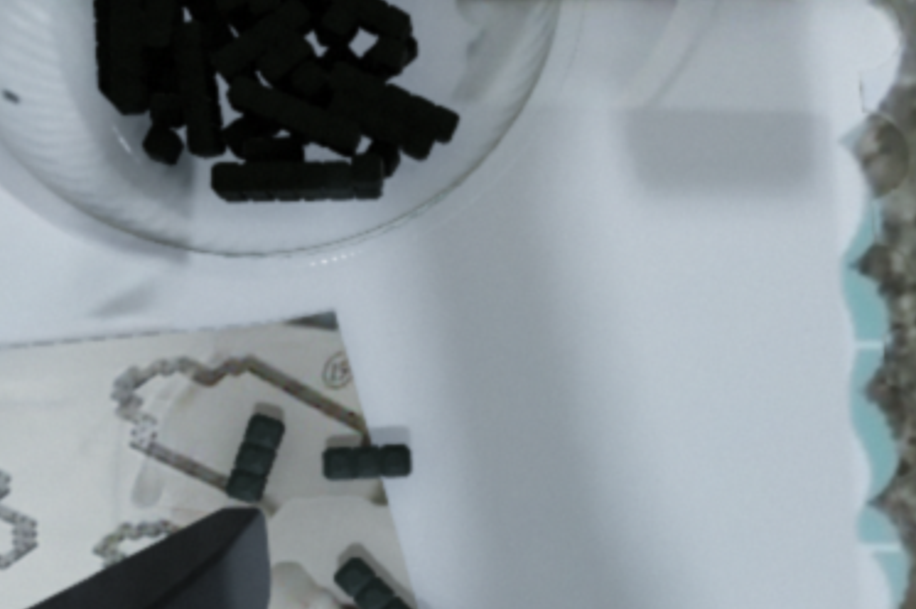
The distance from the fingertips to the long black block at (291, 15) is 23 cm.
